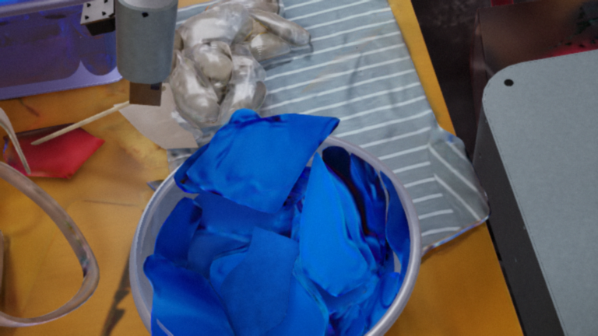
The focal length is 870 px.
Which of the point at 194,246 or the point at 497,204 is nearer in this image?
the point at 194,246

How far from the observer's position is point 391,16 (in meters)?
0.978

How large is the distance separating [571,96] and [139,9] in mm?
664

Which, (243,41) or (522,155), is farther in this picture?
(522,155)

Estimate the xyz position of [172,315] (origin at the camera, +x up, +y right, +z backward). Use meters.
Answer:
(-0.115, -0.098, -0.674)

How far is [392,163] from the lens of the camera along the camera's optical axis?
85.6 cm

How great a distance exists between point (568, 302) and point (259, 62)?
1.401ft

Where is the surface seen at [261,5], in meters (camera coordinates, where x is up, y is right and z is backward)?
(0.185, -0.043, -0.983)

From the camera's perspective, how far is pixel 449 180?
2.750 feet

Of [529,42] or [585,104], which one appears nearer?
[585,104]

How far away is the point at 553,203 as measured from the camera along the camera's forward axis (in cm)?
102.2

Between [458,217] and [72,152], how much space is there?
0.393 metres

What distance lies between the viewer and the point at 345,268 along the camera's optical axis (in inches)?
28.29

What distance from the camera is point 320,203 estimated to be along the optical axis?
0.735m

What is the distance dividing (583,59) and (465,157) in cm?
39.3

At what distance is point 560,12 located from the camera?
1508 millimetres

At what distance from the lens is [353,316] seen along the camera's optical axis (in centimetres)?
70.2
